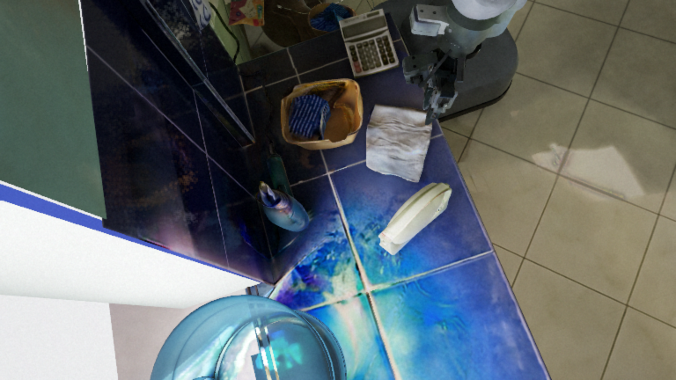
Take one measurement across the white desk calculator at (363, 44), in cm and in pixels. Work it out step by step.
Actual size ≈ 12.1 cm
Opposite edges: (346, 49), (390, 37)
Apparent size = √((390 - 346)² + (49 - 37)²) = 46 px
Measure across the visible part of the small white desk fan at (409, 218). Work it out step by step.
Actual size ≈ 17.8 cm
Opposite edges: (380, 245), (448, 184)
Apparent size = √((448 - 380)² + (245 - 184)²) = 91 px
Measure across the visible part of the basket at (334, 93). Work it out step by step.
Actual size ≈ 20.0 cm
Opposite edges: (280, 118), (363, 110)
Apparent size = √((363 - 280)² + (118 - 110)²) = 83 px
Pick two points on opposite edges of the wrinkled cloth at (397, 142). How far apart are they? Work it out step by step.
Actual size ≈ 15.4 cm
Opposite edges: (366, 138), (428, 146)
Apparent size = √((428 - 366)² + (146 - 138)²) = 63 px
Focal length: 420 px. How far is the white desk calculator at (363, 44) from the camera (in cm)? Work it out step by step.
Depth = focal length × actual size / apparent size = 420 × 12.1 / 46 = 110.5 cm
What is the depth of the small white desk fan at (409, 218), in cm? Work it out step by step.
Depth = focal length × actual size / apparent size = 420 × 17.8 / 91 = 82.2 cm
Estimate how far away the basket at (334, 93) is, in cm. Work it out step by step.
Depth = focal length × actual size / apparent size = 420 × 20.0 / 83 = 101.2 cm
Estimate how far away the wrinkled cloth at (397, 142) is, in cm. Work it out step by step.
Depth = focal length × actual size / apparent size = 420 × 15.4 / 63 = 102.7 cm
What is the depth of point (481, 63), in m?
1.74
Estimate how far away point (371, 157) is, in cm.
105.0
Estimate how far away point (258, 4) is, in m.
1.75
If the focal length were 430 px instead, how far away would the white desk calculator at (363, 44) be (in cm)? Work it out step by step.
Depth = focal length × actual size / apparent size = 430 × 12.1 / 46 = 113.1 cm
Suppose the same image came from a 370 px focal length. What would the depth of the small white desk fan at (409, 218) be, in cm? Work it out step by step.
Depth = focal length × actual size / apparent size = 370 × 17.8 / 91 = 72.4 cm
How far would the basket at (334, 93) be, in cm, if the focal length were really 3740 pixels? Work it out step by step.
Depth = focal length × actual size / apparent size = 3740 × 20.0 / 83 = 901.2 cm
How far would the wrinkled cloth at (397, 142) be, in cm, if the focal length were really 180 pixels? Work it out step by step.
Depth = focal length × actual size / apparent size = 180 × 15.4 / 63 = 44.0 cm
